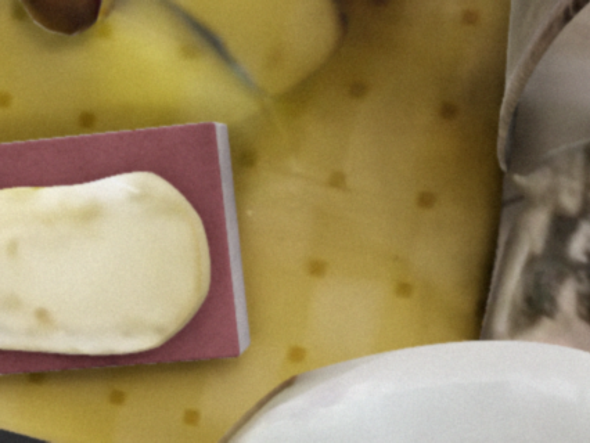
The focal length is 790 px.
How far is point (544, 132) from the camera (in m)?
0.17
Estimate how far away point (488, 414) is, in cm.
8.1
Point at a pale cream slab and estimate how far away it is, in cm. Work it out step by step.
Position in the image: (100, 276)
Edge pixels: (105, 178), (105, 354)
Size in pixels = 354 − 178 = 176 px
Physical size ≈ 4.2 cm
Distance = focal length × physical size ÷ size in pixels = 790 × 4.2 ÷ 176 = 18.9 cm
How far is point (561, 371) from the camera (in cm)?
8.3
